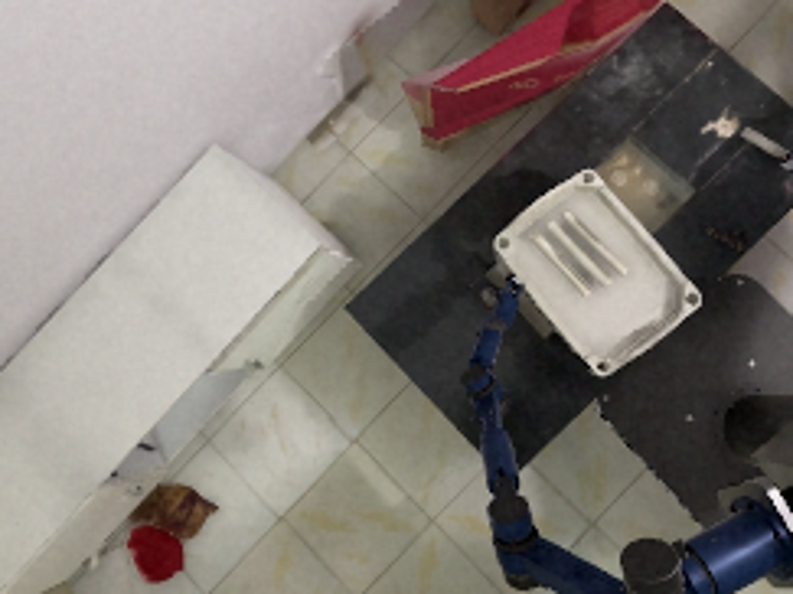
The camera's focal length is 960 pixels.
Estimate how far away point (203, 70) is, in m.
2.15
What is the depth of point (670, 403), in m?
2.26
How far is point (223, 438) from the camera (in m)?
2.81
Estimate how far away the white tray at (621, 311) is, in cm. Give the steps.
Real size ≈ 39.4 cm
Opposite edges: (535, 201), (655, 342)
Size in the image = sqrt((655 - 535)^2 + (342 - 201)^2) = 185 px
Distance from the camera = focal length * real size / size in the image = 960 * 39.4 / 185 = 204.5 cm
